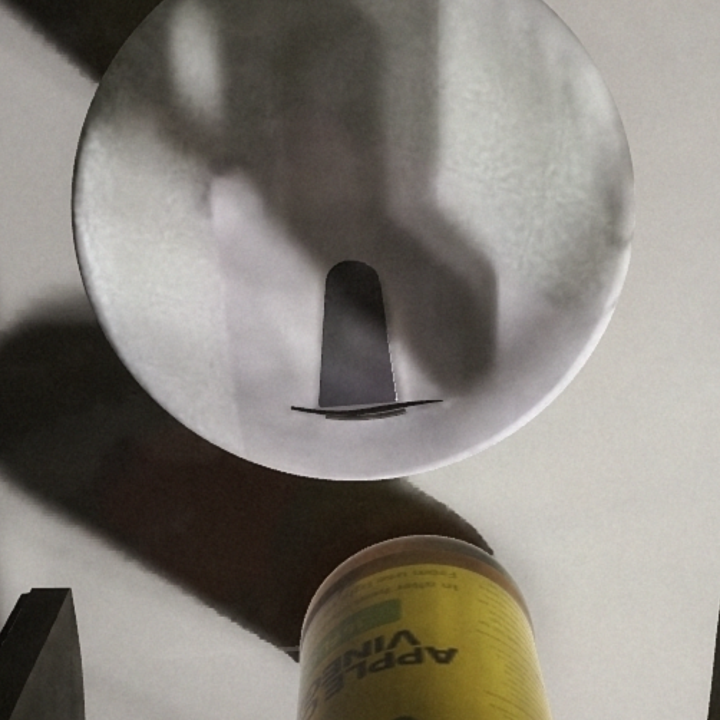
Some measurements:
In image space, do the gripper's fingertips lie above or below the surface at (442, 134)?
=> Below.
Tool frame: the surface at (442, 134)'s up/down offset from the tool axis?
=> Up by 61 mm.
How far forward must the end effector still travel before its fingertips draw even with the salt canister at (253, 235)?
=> 29 mm.
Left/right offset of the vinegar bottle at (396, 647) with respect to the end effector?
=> Right by 6 mm.
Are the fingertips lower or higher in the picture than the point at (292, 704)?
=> Higher.
